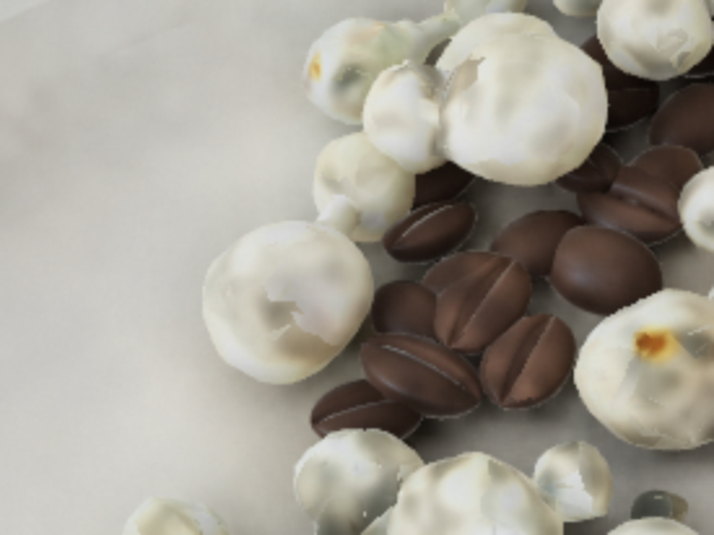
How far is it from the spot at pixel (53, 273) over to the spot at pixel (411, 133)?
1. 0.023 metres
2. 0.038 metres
2. 0.038 metres
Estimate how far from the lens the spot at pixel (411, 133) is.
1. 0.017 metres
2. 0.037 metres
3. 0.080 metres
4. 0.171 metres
4. 0.171 metres
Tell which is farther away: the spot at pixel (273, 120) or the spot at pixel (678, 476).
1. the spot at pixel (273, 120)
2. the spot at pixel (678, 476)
1. the spot at pixel (273, 120)
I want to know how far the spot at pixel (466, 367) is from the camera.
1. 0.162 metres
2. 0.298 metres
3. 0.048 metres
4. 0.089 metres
1. 0.162 metres
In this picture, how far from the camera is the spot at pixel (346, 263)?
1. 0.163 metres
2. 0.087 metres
1. 0.163 metres
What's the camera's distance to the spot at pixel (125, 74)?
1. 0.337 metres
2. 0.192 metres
2. 0.192 metres
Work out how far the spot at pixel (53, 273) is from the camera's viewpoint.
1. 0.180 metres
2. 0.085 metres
1. 0.180 metres
